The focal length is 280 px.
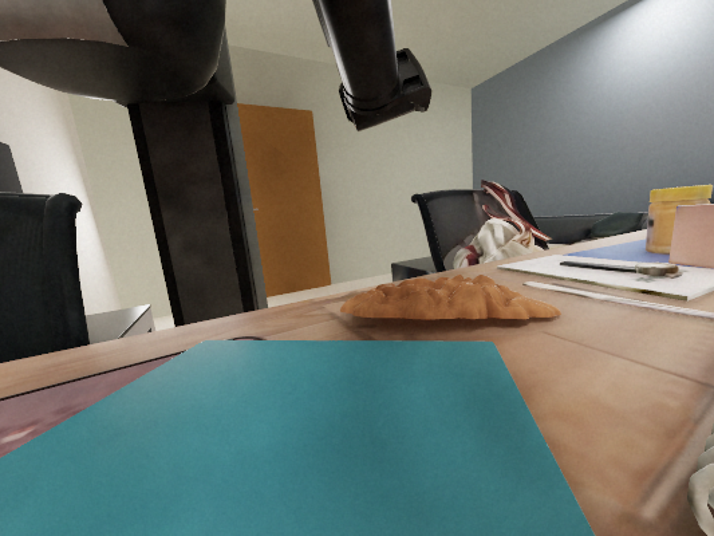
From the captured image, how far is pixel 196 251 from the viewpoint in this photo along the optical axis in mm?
514

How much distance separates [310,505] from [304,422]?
0.126ft

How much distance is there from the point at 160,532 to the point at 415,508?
76mm

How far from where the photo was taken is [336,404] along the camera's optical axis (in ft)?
0.44

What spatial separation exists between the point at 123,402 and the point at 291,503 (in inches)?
4.84

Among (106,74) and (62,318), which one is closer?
(62,318)

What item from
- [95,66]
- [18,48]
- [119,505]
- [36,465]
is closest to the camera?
[119,505]

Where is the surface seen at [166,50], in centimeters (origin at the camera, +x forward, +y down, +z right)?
(30.3, -22.1, -19.1)

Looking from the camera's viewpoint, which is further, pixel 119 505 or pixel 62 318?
pixel 62 318

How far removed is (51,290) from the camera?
0.30 meters

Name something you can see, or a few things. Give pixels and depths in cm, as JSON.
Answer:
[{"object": "white booklet", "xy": [709, 279], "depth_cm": 26.3}, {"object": "pink phone stand", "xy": [711, 225], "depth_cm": 30.0}, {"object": "black wristwatch", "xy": [662, 270], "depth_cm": 27.7}]

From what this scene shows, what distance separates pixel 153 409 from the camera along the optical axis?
14.9 cm

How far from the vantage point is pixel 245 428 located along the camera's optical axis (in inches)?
5.00

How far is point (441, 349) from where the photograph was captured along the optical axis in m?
0.18

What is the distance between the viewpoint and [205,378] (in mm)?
174

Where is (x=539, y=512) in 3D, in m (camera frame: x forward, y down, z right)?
(0.077, 0.070, 0.053)

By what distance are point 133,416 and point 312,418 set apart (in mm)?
91

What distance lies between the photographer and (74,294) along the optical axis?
31.0cm
